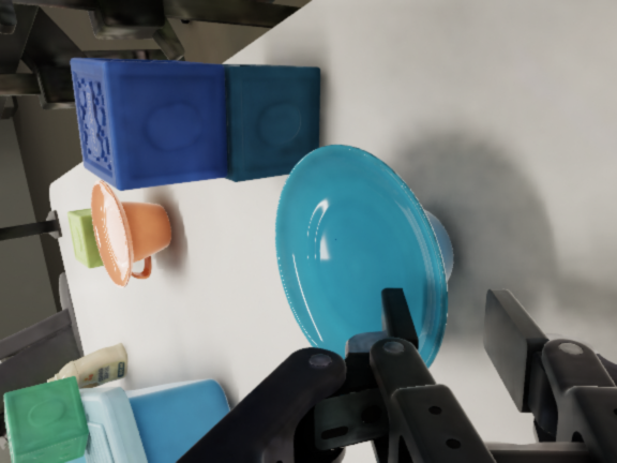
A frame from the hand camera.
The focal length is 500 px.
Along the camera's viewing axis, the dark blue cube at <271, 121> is 0.248 meters out.
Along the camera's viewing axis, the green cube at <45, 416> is 0.412 meters out.
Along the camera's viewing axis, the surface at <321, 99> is 0.262 meters out.
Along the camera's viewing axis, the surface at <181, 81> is 0.222 meters out.
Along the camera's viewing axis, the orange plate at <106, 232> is 0.476 meters out.
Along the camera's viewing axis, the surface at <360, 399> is 0.115 meters out.
